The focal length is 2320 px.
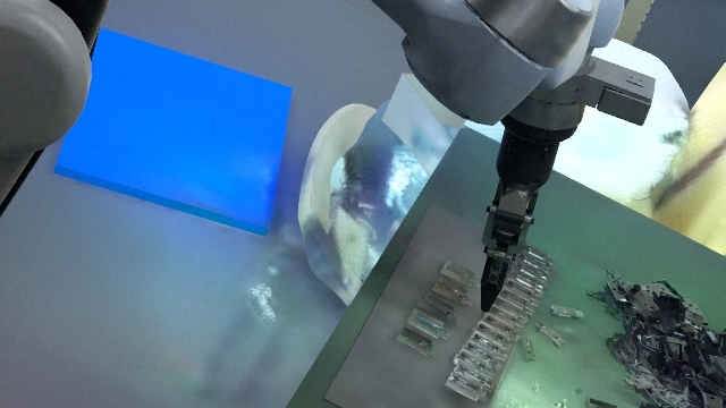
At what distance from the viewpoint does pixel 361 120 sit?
365.7cm

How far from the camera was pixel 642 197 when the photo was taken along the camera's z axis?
3400mm

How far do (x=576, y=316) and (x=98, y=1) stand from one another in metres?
0.569

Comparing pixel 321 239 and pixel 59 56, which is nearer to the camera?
pixel 59 56

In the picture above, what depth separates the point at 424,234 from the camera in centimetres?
221.3

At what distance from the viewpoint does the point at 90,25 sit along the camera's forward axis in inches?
76.20

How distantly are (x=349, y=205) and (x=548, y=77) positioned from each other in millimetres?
1604

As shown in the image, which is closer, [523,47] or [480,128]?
[523,47]

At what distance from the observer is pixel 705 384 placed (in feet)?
6.982

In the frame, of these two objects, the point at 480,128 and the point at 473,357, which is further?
the point at 480,128

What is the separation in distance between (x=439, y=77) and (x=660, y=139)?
6.490 feet

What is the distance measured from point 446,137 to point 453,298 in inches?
50.13

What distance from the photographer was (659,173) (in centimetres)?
345.8

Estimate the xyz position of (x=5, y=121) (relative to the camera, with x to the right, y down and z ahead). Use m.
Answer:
(-0.291, -0.067, 1.884)

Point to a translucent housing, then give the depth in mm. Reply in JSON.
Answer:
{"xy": [432, 324], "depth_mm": 2083}

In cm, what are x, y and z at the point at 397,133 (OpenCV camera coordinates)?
(5.2, -10.7, 350.0)

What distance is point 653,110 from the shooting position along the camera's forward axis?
140.15 inches

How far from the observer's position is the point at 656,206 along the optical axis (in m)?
3.637
